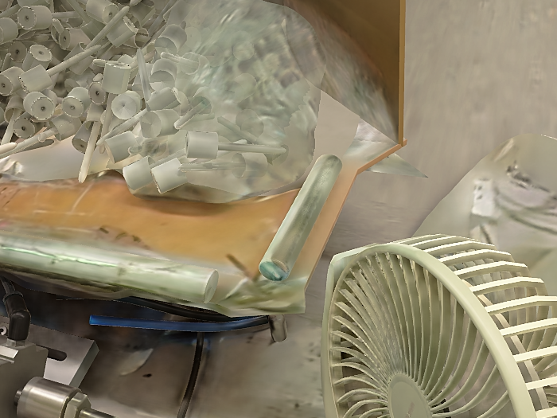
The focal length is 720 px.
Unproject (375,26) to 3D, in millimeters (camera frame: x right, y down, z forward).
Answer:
(74, -138, 536)

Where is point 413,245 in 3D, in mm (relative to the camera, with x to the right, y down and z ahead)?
(64, 17, 339)

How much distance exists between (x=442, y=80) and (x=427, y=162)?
17.1 centimetres

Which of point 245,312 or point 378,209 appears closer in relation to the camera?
point 245,312

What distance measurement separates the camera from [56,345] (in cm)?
53.5

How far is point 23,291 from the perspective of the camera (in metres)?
0.638

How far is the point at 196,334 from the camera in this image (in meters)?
0.581

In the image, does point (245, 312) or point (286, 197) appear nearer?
point (245, 312)

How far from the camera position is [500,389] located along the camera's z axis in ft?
1.031

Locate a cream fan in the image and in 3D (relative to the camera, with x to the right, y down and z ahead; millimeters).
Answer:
(410,377), at (63, 80, 344)

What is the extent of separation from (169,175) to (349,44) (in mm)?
188

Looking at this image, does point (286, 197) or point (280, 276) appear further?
point (286, 197)

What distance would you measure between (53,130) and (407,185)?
0.336m

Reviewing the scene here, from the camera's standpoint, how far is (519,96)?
2.676ft

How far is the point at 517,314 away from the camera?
1.155 ft

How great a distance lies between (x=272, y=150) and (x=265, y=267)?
102 millimetres

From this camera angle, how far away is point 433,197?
0.689 meters

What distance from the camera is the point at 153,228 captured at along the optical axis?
1.706 feet
